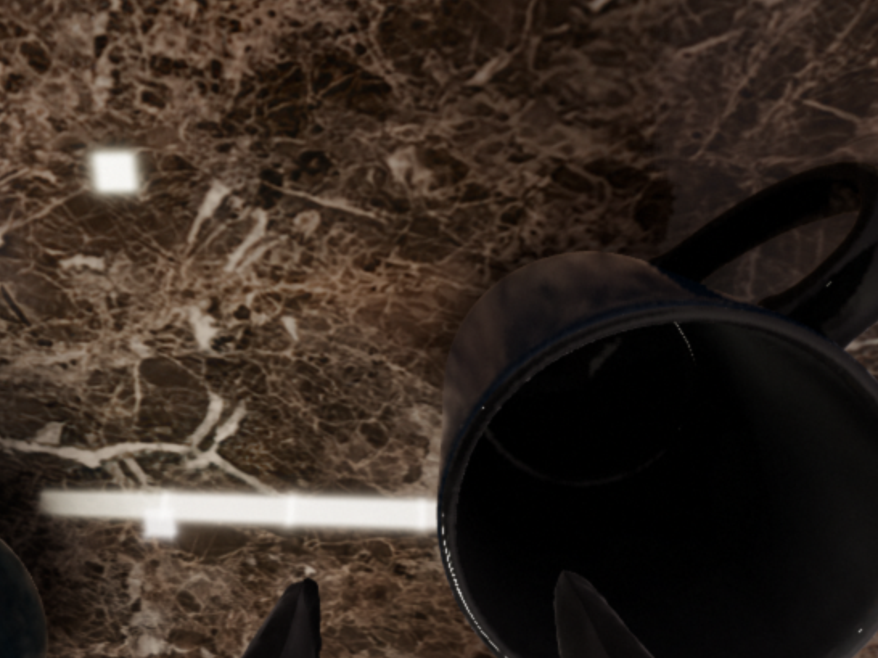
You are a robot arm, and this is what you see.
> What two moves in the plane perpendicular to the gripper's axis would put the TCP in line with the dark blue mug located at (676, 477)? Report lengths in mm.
right: 80 mm; down: 36 mm
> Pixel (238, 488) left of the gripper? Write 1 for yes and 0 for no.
1
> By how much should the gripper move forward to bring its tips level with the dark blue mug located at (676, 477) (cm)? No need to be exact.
8 cm
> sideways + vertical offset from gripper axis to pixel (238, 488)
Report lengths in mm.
left: 65 mm; down: 64 mm
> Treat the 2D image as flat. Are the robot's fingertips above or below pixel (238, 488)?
below
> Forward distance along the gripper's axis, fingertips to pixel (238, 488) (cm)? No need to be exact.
10 cm
